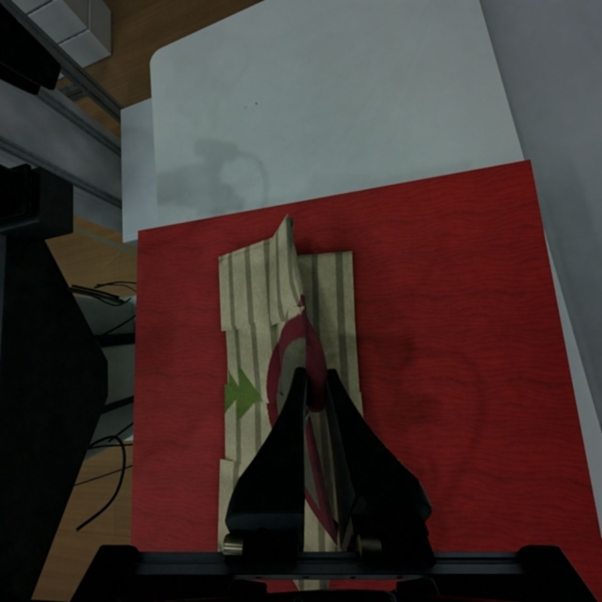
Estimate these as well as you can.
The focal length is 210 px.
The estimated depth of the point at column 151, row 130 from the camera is 36.8 in.
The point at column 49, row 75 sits 6.3 in from the camera.
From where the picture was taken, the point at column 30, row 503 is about 12.8 in away.
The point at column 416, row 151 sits 12.8 in from the camera.
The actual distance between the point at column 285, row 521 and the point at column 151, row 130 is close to 53.5 in.
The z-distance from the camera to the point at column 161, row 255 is 11.2 in.
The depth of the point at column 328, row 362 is 8.5 in.
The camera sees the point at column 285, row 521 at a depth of 2.5 in.
